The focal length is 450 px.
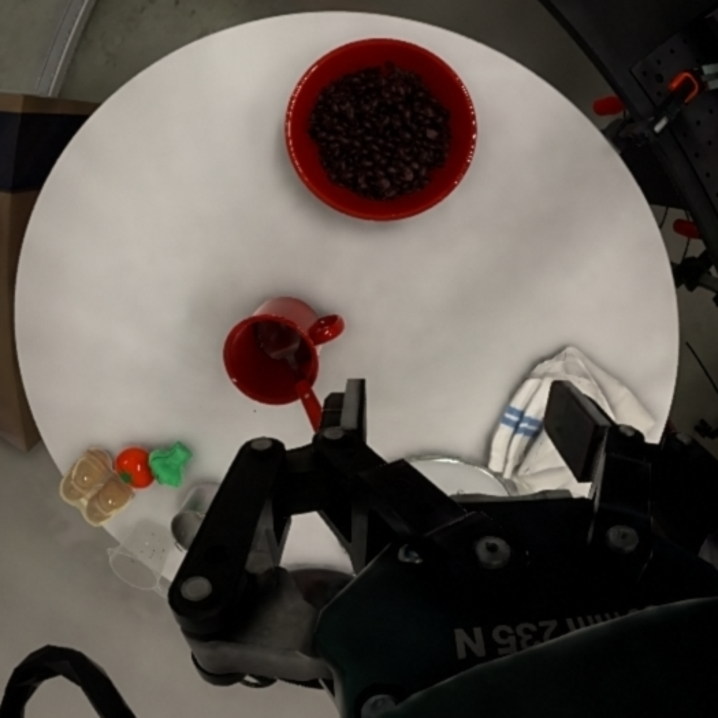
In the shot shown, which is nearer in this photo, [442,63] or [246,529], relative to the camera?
[246,529]

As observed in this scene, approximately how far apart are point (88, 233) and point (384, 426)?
0.422 m

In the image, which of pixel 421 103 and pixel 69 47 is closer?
pixel 421 103

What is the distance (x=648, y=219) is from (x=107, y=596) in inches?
43.53

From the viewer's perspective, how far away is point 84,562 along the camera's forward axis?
782 millimetres

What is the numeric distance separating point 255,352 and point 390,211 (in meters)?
0.210

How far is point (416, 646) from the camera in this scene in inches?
2.37

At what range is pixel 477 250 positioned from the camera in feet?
1.439

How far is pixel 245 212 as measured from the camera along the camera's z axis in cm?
43.8

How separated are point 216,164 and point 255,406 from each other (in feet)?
0.915

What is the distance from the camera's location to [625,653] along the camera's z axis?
0.032 meters

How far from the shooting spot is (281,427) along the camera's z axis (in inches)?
21.22

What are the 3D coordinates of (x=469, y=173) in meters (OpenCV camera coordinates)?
(0.107, -0.181, 0.408)

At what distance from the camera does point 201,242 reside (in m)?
0.453

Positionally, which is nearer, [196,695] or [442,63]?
[442,63]

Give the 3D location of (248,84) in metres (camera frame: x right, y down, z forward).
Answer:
(-0.110, -0.272, 0.383)

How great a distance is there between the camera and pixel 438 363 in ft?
1.612
